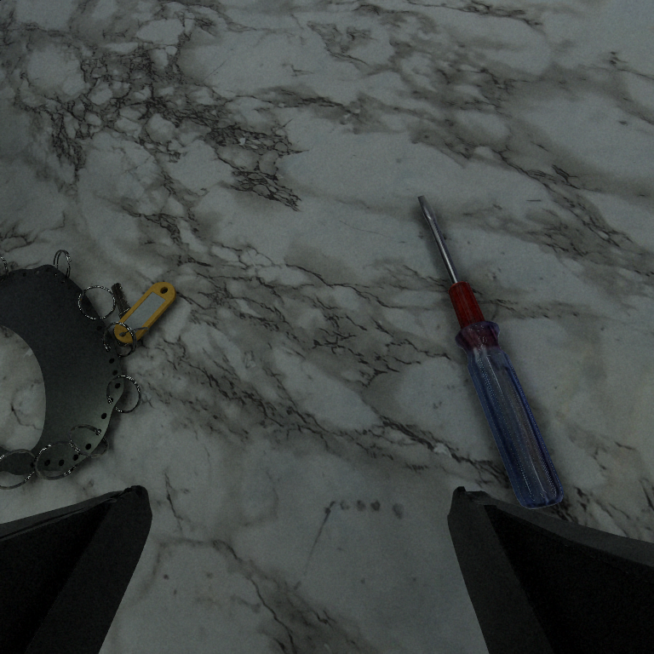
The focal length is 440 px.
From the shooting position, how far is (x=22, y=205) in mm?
369

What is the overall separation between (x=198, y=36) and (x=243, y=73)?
8.7 centimetres

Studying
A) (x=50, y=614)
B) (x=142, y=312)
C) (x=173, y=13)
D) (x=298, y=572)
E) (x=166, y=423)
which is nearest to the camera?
(x=50, y=614)

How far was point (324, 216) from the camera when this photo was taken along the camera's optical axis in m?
0.308

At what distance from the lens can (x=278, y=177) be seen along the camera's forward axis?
332 millimetres

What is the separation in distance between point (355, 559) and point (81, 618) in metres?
0.149

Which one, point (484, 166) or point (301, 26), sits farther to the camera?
point (301, 26)

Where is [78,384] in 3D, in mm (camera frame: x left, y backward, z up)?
(158, -278, -37)

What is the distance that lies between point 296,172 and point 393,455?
0.713ft

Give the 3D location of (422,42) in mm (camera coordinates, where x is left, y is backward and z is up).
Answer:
(-81, -368, 240)

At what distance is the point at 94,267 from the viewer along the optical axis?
0.325 m

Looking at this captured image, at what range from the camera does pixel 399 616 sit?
0.201 meters

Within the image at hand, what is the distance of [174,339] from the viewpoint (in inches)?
11.27

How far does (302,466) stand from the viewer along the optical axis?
237 mm

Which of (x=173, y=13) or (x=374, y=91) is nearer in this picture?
(x=374, y=91)

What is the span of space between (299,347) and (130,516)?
6.43 inches

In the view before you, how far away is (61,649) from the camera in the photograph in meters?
0.084

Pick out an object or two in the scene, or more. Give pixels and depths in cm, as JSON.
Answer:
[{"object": "flat ring shaped plate", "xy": [60, 315], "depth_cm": 30.5}]
